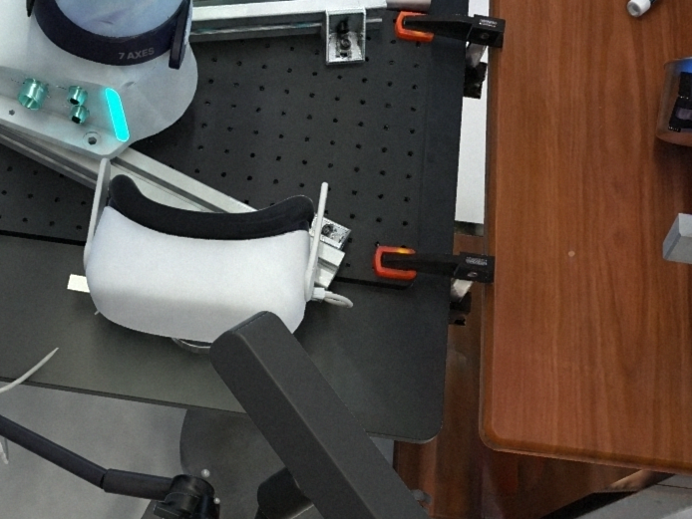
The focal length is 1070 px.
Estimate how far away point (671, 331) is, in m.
0.985
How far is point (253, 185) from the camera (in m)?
1.028
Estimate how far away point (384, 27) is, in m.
1.102
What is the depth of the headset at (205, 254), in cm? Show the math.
Real span ≈ 18.8 cm
Edges: (86, 242), (317, 267)
Apparent span = √((317 − 86)² + (267 − 242)²) = 232 px
Depth = focal length × real span / apparent span = 1070 × 18.8 / 232 = 86.7 cm
